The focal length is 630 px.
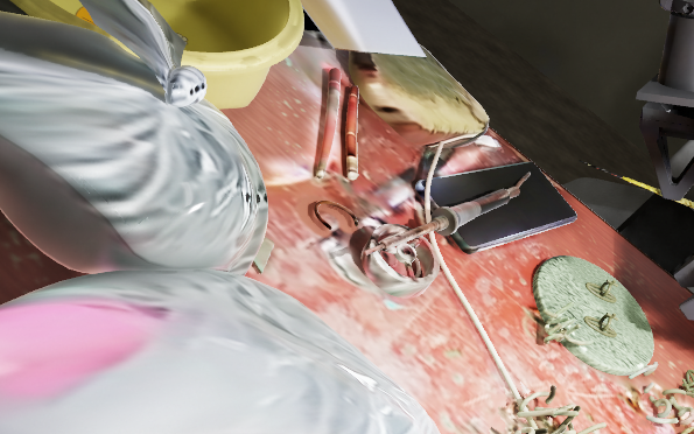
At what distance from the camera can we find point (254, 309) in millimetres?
296

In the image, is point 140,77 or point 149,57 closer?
point 149,57

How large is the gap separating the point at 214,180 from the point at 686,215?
0.963 m

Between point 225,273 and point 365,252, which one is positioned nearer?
point 225,273

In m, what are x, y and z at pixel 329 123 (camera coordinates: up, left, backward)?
(0.081, 0.015, -0.539)

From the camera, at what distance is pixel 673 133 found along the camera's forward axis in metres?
0.514

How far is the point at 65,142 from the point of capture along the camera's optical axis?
0.272m

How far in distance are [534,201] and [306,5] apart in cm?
27.9

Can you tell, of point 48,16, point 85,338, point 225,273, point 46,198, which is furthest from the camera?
point 48,16

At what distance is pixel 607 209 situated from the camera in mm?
1312

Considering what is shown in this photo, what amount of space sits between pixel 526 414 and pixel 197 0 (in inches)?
17.73

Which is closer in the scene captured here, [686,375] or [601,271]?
[686,375]

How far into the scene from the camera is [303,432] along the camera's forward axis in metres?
0.232

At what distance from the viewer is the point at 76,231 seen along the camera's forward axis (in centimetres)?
28.1

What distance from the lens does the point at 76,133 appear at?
0.275 metres

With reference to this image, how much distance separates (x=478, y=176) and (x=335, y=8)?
0.209 m

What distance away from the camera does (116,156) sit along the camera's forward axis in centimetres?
27.3

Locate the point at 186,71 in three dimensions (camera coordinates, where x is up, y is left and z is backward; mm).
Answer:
(72, 80, -312)

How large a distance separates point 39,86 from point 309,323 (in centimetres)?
16.8

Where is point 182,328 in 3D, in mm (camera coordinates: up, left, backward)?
(-45, 67, -257)

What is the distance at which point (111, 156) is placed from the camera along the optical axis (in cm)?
27.2

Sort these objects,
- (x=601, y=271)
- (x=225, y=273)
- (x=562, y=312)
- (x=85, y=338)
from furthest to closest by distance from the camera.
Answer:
(x=601, y=271) > (x=562, y=312) > (x=225, y=273) > (x=85, y=338)

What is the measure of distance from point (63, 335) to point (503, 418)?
288 millimetres
